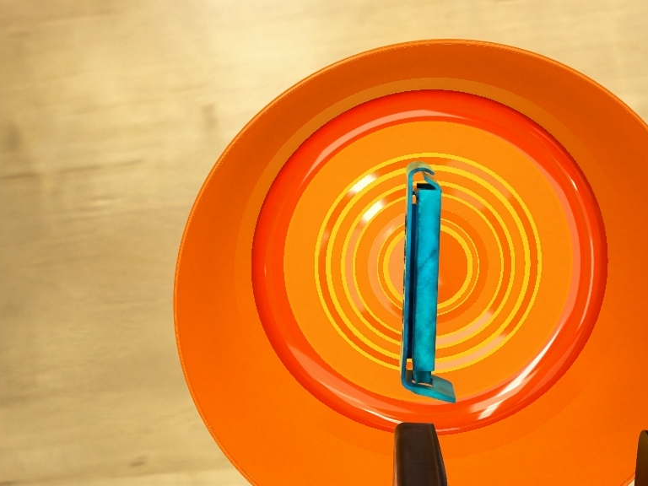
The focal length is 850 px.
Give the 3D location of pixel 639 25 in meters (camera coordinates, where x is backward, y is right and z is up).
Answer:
(-0.220, 0.082, 0.057)

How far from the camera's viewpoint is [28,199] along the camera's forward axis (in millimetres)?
238

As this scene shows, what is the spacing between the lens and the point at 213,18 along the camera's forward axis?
0.738 feet

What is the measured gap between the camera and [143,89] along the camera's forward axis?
0.753 ft

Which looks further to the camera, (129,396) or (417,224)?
(129,396)

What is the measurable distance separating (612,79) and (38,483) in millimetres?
200

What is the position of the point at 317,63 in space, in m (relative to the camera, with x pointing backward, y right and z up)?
(-0.226, -0.002, 0.047)

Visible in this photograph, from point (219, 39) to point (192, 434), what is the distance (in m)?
0.112

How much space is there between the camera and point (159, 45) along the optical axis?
22.7 centimetres

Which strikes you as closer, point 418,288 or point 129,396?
point 418,288

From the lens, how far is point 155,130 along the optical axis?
0.761ft

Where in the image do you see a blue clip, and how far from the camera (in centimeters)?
(418, 224), 21.6 centimeters

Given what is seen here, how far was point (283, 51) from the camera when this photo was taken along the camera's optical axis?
226 mm

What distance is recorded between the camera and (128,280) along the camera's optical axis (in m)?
0.241

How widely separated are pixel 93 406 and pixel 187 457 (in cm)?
3.1

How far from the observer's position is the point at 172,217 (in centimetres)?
23.7
